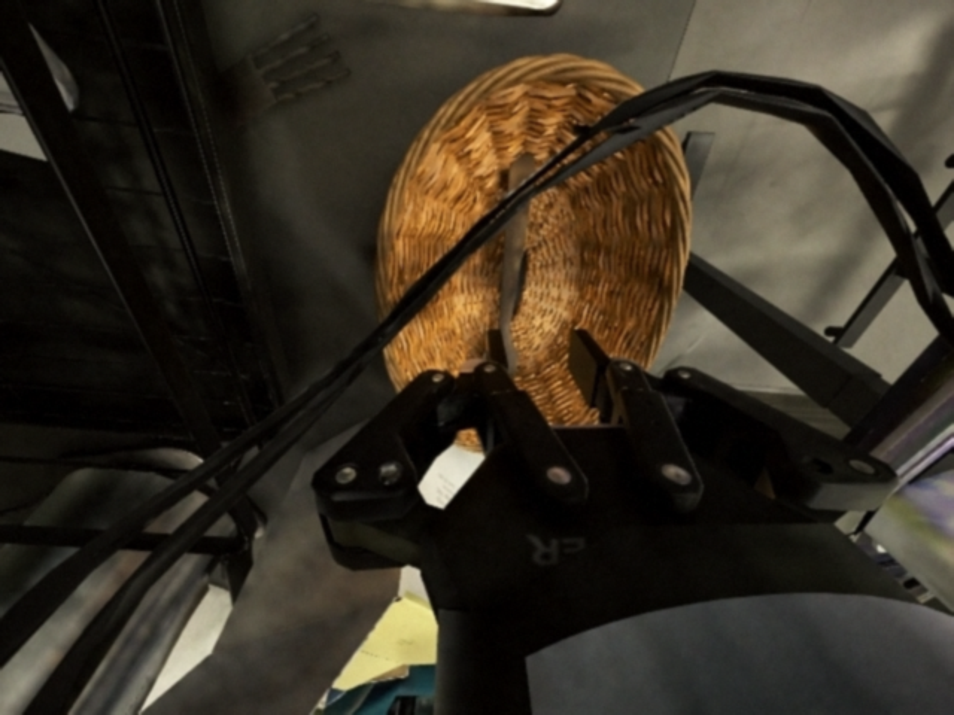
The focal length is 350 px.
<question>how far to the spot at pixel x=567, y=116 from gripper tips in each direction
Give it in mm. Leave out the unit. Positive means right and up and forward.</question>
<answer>(12, 97, 29)</answer>
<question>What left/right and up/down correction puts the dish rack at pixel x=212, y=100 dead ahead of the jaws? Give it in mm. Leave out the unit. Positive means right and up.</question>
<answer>(-144, 104)</answer>
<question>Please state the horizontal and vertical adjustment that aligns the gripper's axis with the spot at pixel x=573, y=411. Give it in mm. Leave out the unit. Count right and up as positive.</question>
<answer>(42, -76)</answer>
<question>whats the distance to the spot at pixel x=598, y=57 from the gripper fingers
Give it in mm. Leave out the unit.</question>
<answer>145</answer>
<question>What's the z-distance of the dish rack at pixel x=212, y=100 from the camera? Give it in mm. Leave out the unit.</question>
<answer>156</answer>
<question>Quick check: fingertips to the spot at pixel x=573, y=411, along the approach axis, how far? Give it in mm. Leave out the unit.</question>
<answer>49</answer>
